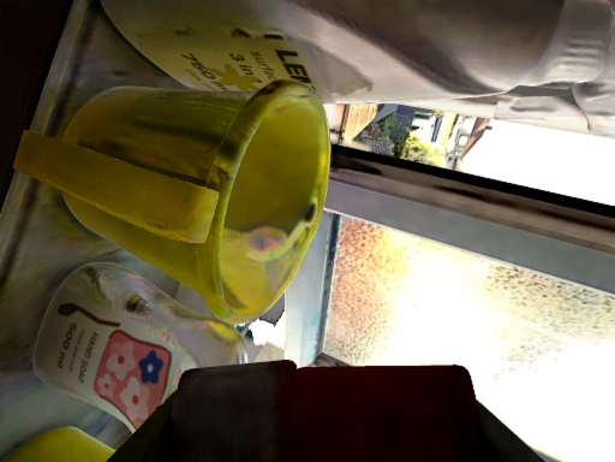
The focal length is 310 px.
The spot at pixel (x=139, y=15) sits seventeen centimetres from the camera.
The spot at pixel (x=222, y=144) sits thirteen centimetres from the camera.
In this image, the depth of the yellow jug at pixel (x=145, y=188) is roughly eleven centimetres.
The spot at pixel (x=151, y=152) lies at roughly fifteen centimetres from the camera.
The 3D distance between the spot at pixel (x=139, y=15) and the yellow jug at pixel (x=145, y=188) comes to twelve centimetres.
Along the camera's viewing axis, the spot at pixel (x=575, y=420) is forty-two centimetres out.
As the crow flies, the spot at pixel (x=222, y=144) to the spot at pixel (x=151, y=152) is five centimetres.
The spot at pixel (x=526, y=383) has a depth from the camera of forty-two centimetres.
